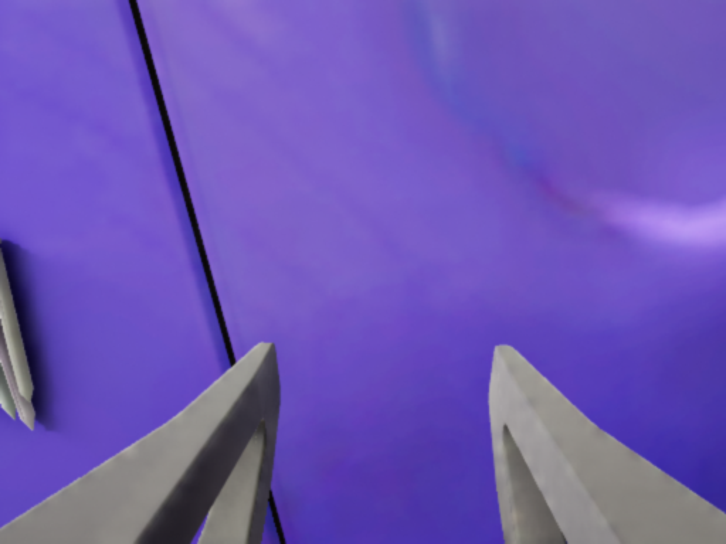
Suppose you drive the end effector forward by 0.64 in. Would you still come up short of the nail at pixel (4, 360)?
Yes.

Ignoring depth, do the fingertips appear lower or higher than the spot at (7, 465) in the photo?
Higher.

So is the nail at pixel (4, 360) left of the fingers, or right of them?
left

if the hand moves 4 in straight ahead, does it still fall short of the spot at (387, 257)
No.

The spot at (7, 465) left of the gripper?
Yes.

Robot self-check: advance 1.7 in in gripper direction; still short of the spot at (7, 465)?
No.

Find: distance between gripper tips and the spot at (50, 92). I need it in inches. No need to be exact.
4

